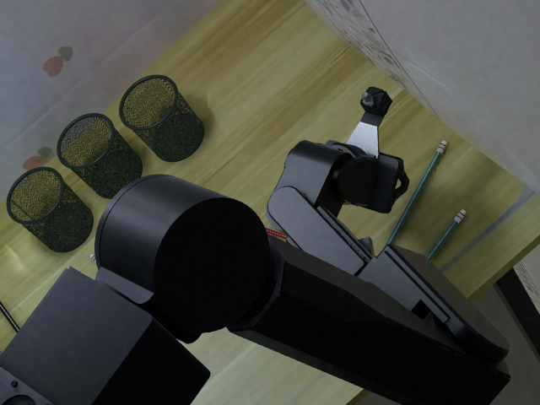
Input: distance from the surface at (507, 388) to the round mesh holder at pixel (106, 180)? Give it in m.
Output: 0.83 metres.
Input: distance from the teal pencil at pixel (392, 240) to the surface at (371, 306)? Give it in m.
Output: 0.47 metres.
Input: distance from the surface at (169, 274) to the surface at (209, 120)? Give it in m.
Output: 0.84 metres.
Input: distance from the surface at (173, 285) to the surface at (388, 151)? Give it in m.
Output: 0.73 metres.
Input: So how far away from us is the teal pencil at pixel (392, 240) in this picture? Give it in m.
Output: 1.87 metres.
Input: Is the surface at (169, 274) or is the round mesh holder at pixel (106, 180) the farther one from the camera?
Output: The round mesh holder at pixel (106, 180).
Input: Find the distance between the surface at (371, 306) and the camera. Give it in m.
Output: 1.40 metres.
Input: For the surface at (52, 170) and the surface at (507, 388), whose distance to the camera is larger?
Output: The surface at (507, 388).
